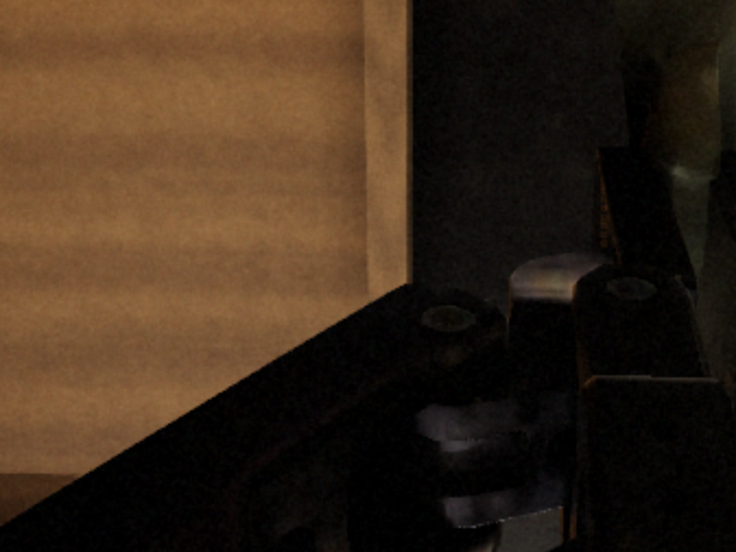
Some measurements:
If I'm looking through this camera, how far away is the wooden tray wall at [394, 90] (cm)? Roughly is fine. 25
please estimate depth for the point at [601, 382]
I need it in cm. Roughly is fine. 10
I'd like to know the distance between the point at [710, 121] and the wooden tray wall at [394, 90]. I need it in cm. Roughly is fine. 10
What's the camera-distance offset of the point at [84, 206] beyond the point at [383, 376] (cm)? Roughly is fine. 17
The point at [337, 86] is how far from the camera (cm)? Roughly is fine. 27
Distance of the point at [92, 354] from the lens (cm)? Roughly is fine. 30
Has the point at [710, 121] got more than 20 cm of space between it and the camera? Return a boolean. false
